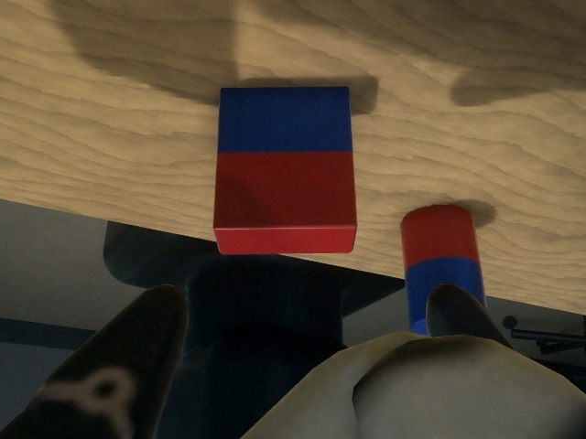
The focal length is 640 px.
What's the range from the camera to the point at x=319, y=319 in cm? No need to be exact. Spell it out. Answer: forty-six centimetres
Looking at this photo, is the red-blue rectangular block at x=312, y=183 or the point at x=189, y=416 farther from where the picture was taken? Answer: the point at x=189, y=416
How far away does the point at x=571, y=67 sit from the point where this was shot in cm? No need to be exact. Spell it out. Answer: twelve centimetres
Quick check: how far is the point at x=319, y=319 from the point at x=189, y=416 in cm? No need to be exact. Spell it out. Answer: eleven centimetres
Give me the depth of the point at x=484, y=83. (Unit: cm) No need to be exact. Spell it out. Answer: thirteen centimetres
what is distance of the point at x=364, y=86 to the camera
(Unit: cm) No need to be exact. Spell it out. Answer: thirteen centimetres
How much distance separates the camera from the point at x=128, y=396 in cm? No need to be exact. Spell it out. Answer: nine centimetres
